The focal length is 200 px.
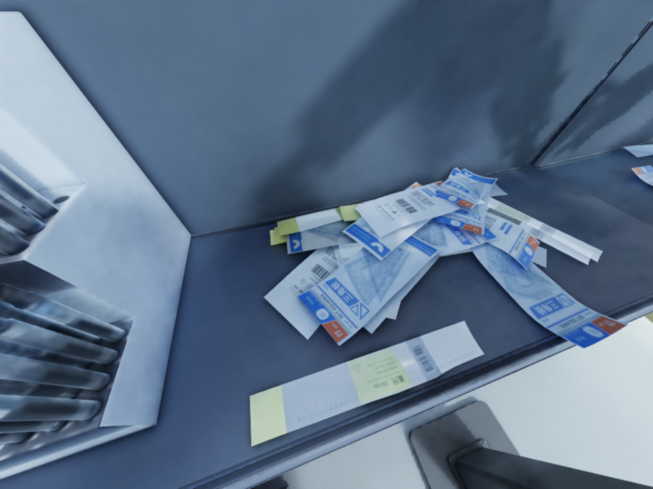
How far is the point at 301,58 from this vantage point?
22.0 centimetres

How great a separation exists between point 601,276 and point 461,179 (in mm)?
240

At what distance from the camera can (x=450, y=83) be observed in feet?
0.94

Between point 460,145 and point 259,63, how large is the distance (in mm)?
360

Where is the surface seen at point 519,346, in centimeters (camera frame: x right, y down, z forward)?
(21.7, 11.5, 22.5)

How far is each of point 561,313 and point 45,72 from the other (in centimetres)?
56.1

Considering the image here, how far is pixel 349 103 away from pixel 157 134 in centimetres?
23.6

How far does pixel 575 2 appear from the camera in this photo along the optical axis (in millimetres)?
258

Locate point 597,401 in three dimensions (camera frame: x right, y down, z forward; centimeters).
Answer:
(136.6, 79.1, 100.9)

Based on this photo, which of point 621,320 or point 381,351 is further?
point 621,320

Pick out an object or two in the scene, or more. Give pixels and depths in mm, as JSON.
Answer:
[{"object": "rounded rod", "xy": [38, 407], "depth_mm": 114}, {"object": "ruler packet", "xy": [398, 368], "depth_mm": 204}]

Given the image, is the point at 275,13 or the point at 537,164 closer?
the point at 275,13

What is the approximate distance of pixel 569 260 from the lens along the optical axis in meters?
0.30

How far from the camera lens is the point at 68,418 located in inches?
5.07

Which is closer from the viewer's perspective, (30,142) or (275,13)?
(30,142)

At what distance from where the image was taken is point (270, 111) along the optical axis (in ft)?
0.81

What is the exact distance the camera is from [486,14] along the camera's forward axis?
23.9 cm

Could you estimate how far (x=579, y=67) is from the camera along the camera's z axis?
32.8 cm
